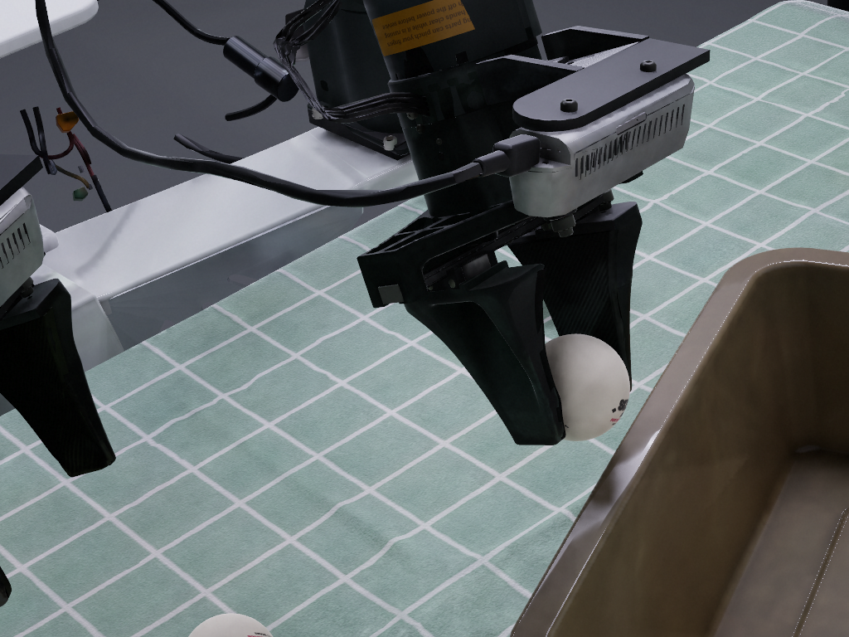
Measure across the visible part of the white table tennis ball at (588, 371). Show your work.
Real size ~ 3.8 cm
Edge pixels: (581, 334), (601, 434)
Size in the image = sqrt((601 - 581)**2 + (434 - 334)**2) = 102 px
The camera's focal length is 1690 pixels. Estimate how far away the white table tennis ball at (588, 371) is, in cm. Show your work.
Distance = focal length * real size / size in the image = 1690 * 3.8 / 102 = 63.0 cm
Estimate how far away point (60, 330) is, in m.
0.619
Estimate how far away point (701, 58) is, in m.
0.568
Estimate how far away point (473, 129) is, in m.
0.590
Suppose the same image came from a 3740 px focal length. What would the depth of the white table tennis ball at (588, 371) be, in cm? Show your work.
Distance = focal length * real size / size in the image = 3740 * 3.8 / 102 = 139.3 cm
